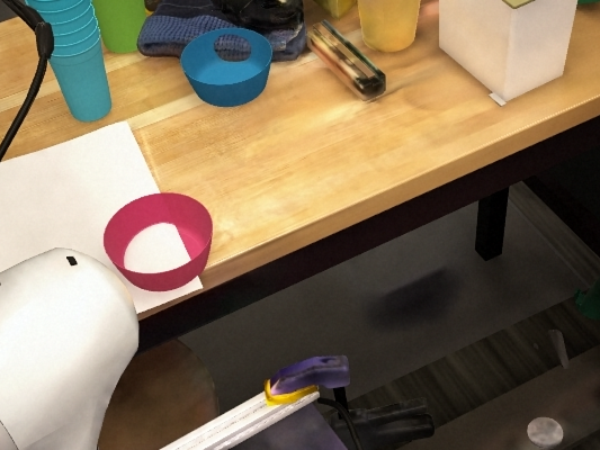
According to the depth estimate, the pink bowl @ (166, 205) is 1.13 m from the camera.
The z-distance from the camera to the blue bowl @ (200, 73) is 1.33 m.
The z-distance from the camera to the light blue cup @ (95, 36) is 1.21 m.
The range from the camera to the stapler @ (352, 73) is 1.27 m.
